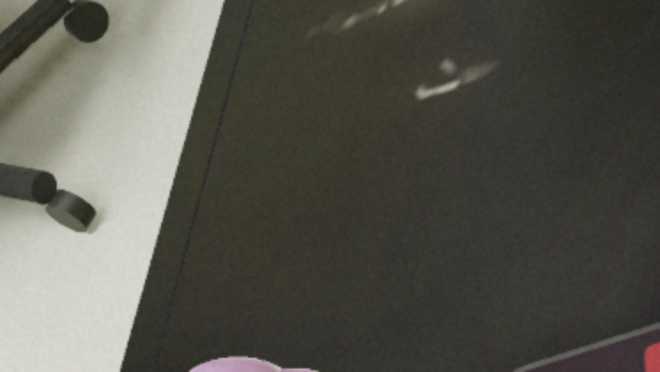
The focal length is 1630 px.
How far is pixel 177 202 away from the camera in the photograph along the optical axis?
1.608 ft

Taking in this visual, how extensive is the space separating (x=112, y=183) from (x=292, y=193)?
1506 millimetres

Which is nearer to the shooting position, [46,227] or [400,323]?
[400,323]

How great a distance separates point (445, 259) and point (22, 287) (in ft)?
5.15

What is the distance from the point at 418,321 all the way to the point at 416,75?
8.8 centimetres

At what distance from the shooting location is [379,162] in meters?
0.45

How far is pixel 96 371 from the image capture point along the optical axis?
173.9 cm

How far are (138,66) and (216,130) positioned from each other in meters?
1.59

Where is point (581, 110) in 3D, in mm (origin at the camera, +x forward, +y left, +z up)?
(410, -63, 19)

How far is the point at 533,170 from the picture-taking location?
0.41 meters

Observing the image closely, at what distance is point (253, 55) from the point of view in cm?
51.4

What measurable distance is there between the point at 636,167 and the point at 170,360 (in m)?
0.14

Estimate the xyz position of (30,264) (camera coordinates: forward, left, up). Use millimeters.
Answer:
(1942, 358, -94)

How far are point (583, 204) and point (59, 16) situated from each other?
5.910 ft

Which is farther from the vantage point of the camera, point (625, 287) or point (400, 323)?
point (400, 323)

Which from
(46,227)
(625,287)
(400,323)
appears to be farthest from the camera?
(46,227)

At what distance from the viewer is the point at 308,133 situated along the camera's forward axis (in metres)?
0.47

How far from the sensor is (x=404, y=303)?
40.6 centimetres

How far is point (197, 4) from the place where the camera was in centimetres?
208.1

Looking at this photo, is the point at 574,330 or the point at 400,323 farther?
the point at 400,323

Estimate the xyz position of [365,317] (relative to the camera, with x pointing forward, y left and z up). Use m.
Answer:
(0.411, -0.009, -0.033)

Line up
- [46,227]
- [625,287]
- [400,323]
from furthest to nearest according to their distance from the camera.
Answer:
1. [46,227]
2. [400,323]
3. [625,287]

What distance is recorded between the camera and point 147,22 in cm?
212.9
